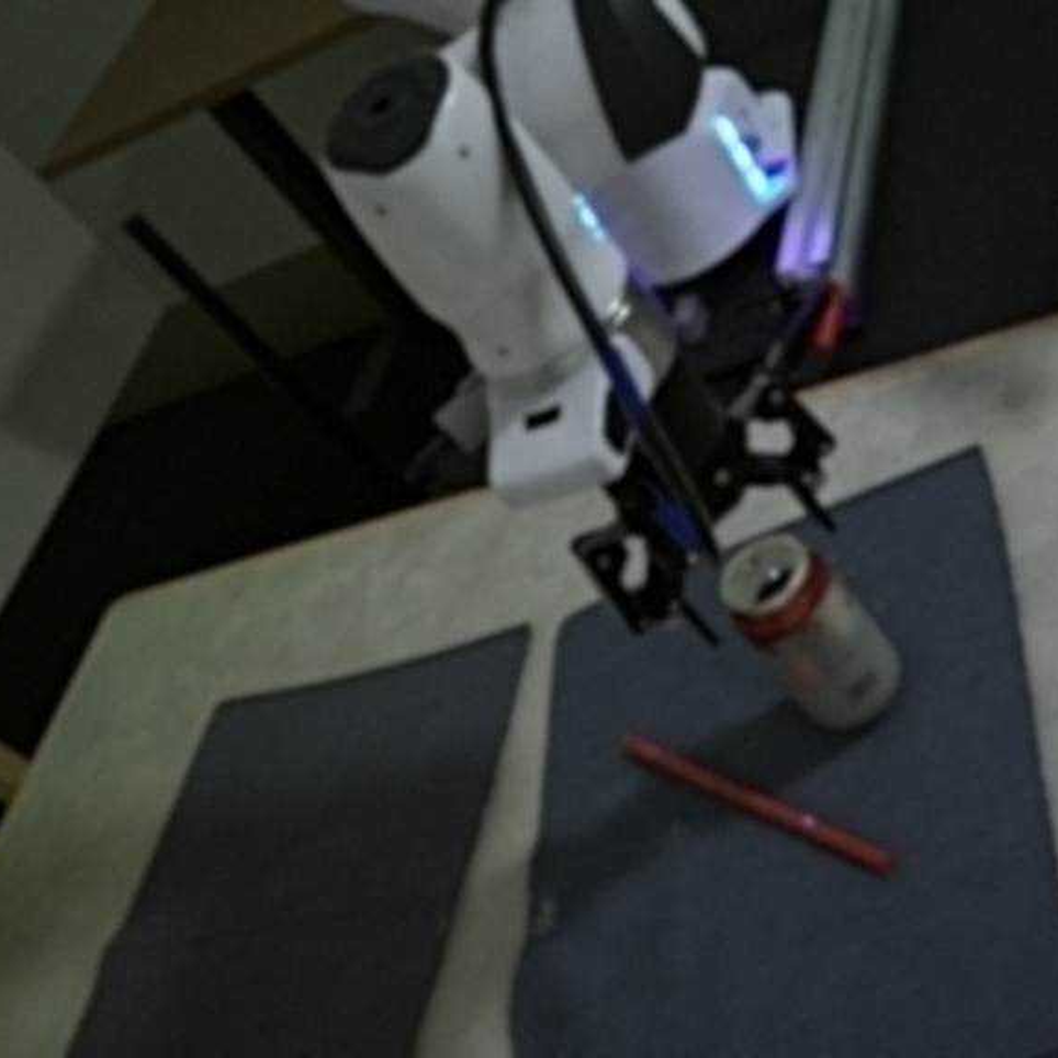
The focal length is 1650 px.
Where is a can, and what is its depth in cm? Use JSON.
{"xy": [832, 686], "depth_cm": 93.2}
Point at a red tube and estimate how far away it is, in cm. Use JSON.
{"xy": [851, 845], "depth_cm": 90.5}
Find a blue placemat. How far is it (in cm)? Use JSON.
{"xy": [379, 818], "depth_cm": 114.5}
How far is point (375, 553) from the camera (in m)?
1.375
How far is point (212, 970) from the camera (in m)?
1.132
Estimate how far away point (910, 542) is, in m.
1.046
